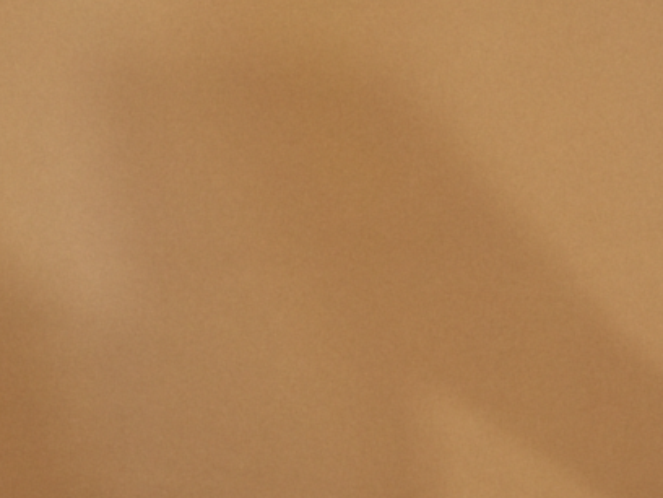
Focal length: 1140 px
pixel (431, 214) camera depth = 0.091 metres
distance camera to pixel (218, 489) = 0.099 metres
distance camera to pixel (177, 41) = 0.087 metres
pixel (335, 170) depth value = 0.090 metres
